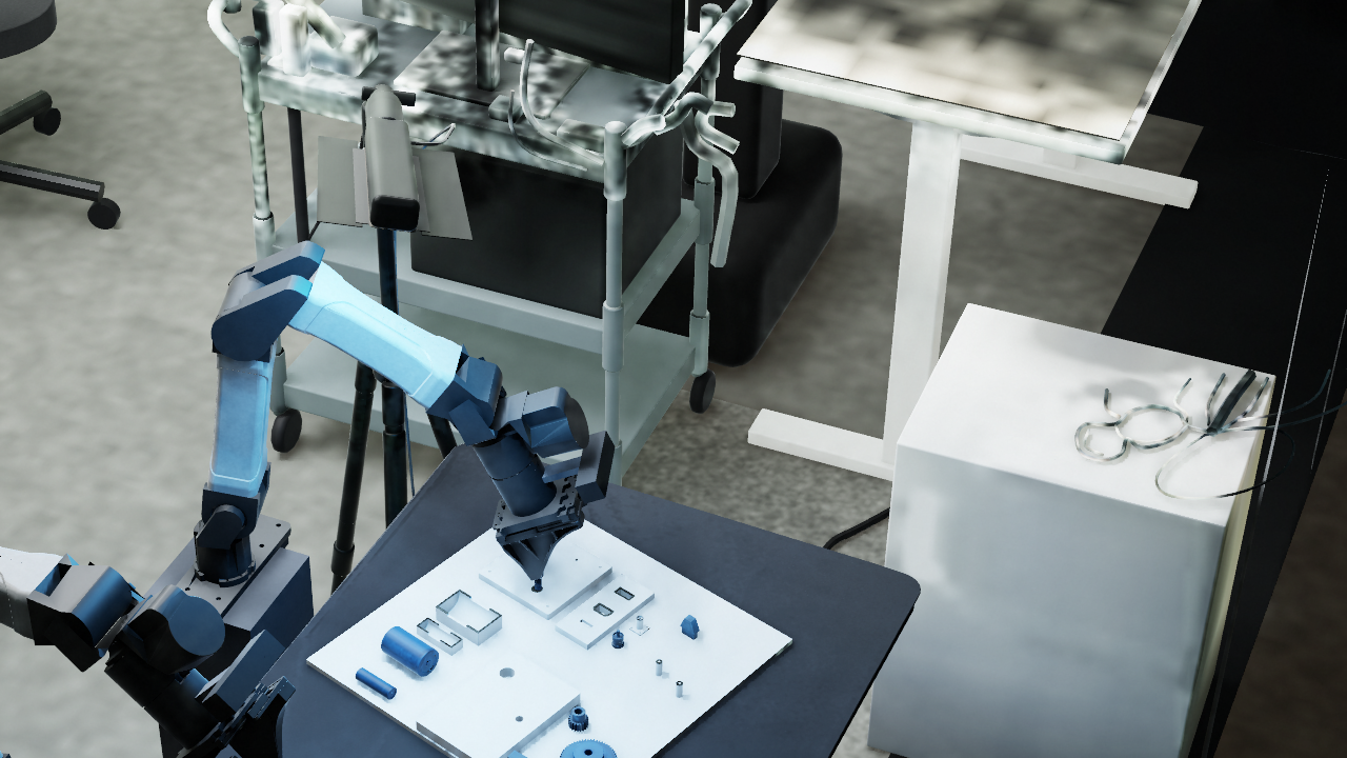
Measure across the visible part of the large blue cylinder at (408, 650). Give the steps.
Actual size ≈ 6.6 cm
Opposite edges: (384, 634), (434, 667)
Size in the image = √((434 - 384)² + (667 - 634)²) = 60 px
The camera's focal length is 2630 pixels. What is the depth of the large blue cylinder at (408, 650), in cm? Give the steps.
Distance from the camera = focal length · actual size / size in the image = 2630 · 6.6 / 60 = 289.3 cm
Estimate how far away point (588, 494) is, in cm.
284.1
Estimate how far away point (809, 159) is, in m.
4.710
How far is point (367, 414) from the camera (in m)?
3.236
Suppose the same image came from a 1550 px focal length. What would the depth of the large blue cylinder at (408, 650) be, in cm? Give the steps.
Distance from the camera = focal length · actual size / size in the image = 1550 · 6.6 / 60 = 170.5 cm
